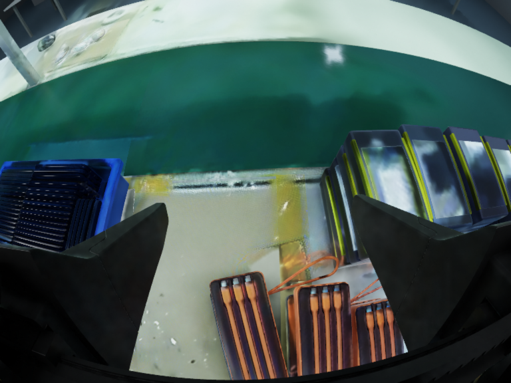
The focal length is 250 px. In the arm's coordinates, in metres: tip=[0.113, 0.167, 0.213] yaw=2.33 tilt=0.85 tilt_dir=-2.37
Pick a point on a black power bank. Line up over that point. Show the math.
Black power bank: at (444, 209)
Going straight down, the gripper lands at: (259, 268)
Error right in the picture ~ 0.212 m
Error up in the picture ~ 0.024 m
Picture right, in the arm's axes = (cos(yaw), sin(yaw)) = (cos(2.33), sin(2.33)) = (-0.688, 0.725)
Picture up, in the arm's axes = (-sin(yaw), cos(yaw)) = (-0.725, -0.688)
Move = error right * picture right + error up * picture up = 0.212 * (-0.688, 0.725) + 0.024 * (-0.725, -0.688) = (-0.163, 0.137) m
Target = tip + move = (0.113, 0.167) + (-0.163, 0.137) = (-0.050, 0.304) m
Length of the move = sqrt((-0.163)**2 + 0.137**2) = 0.213 m
Lined up already (within 0.02 m)? 0.213 >= 0.02, so no
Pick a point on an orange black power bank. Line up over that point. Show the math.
Orange black power bank: at (256, 340)
Going straight down, the gripper lands at: (259, 268)
Error right in the picture ~ -0.008 m
Error up in the picture ~ -0.094 m
Picture right, in the arm's axes = (cos(yaw), sin(yaw)) = (cos(2.33), sin(2.33)) = (-0.688, 0.725)
Picture up, in the arm's axes = (-sin(yaw), cos(yaw)) = (-0.725, -0.688)
Move = error right * picture right + error up * picture up = -0.008 * (-0.688, 0.725) + (-0.094) * (-0.725, -0.688) = (0.074, 0.059) m
Target = tip + move = (0.113, 0.167) + (0.074, 0.059) = (0.187, 0.226) m
Length of the move = sqrt(0.074**2 + 0.059**2) = 0.095 m
Lined up already (within 0.02 m)? 0.095 >= 0.02, so no
